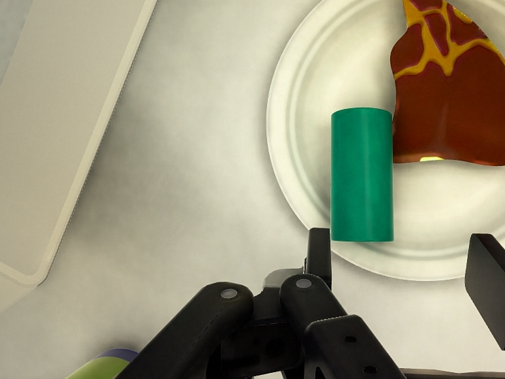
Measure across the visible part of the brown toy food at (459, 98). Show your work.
Actual size ≈ 6.9 cm
Edge pixels: (459, 10), (459, 160)
Apparent size = 160 - 10 = 150 px
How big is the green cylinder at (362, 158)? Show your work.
Actual size ≈ 5.9 cm
Edge pixels: (362, 107), (362, 241)
Apparent size = 241 - 107 = 134 px
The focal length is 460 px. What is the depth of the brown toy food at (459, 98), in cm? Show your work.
Depth = focal length * actual size / apparent size = 460 * 6.9 / 150 = 21.2 cm
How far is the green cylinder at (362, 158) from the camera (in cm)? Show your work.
Depth = focal length * actual size / apparent size = 460 * 5.9 / 134 = 20.3 cm
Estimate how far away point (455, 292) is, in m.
0.233
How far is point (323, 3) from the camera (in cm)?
22.1
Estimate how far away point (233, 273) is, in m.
0.250
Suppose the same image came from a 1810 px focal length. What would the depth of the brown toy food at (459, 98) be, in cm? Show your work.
Depth = focal length * actual size / apparent size = 1810 * 6.9 / 150 = 83.3 cm
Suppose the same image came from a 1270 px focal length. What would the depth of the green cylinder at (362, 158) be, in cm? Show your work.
Depth = focal length * actual size / apparent size = 1270 * 5.9 / 134 = 55.9 cm
